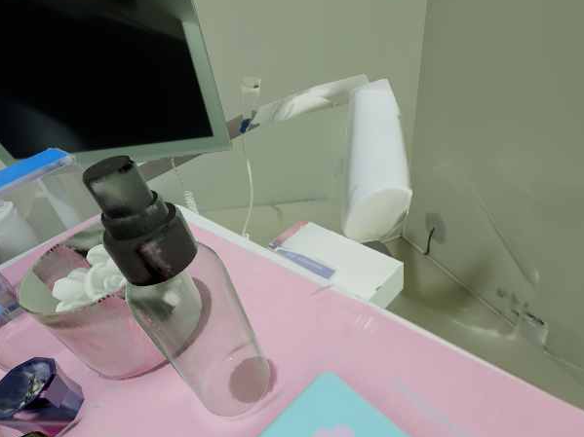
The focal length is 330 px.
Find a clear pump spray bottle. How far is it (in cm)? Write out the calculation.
Pixel: (209, 306)
Edges: (165, 357), (245, 313)
Size in the image = sqrt((245 - 165)^2 + (357 - 313)^2) = 91 px
True size: about 3.4 cm
Distance = focal length * true size / size in the image = 330 * 3.4 / 91 = 12.3 cm
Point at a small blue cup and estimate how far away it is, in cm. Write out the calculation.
Pixel: (64, 396)
Edges: (6, 374), (62, 430)
Size in the image = sqrt((62 - 6)^2 + (430 - 374)^2) = 79 px
True size: about 3.9 cm
Distance = focal length * true size / size in the image = 330 * 3.9 / 79 = 16.3 cm
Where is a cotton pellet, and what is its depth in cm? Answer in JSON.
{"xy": [97, 273], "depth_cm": 18.5}
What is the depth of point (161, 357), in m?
0.183
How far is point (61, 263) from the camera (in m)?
0.196
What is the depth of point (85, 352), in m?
0.168
